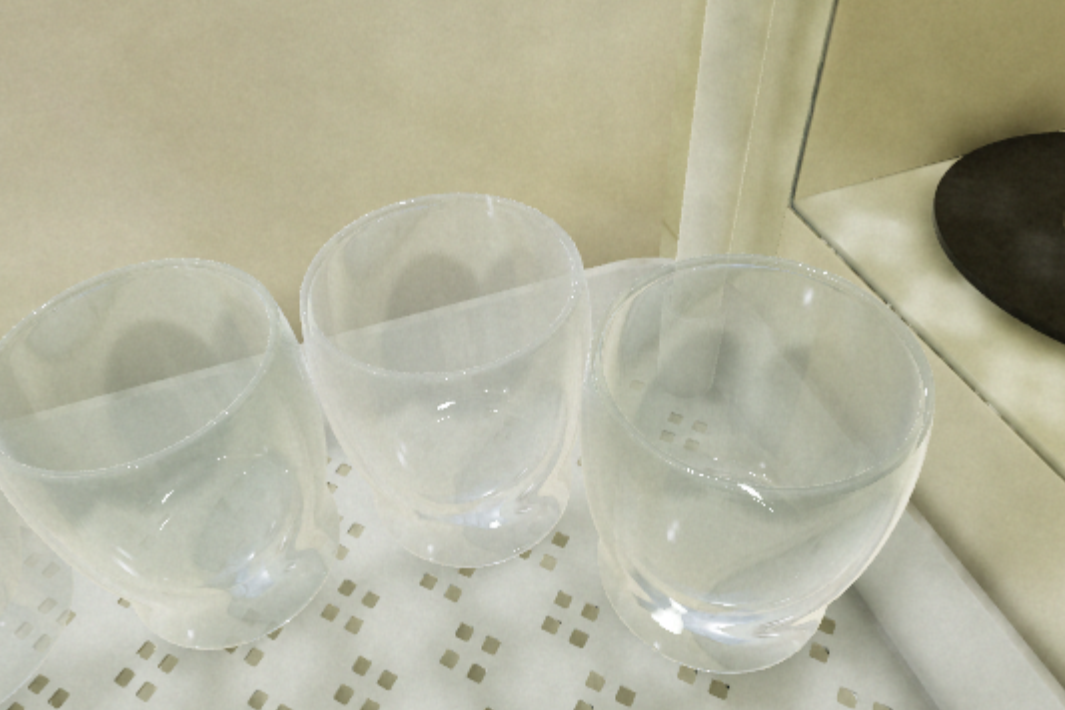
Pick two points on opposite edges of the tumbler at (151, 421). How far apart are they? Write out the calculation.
Actual size ≈ 10.1 cm
Edges: (82, 282), (259, 637)
Size in the image = √((259 − 82)² + (637 − 282)²) = 397 px
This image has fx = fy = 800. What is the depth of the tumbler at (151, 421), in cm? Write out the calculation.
Distance from the camera = focal length × actual size / size in the image = 800 × 10.1 / 397 = 20.4 cm
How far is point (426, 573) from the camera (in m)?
0.227
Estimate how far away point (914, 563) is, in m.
0.190
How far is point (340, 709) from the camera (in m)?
0.201
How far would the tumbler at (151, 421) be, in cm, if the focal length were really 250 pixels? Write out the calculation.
Distance from the camera = focal length × actual size / size in the image = 250 × 10.1 / 397 = 6.4 cm
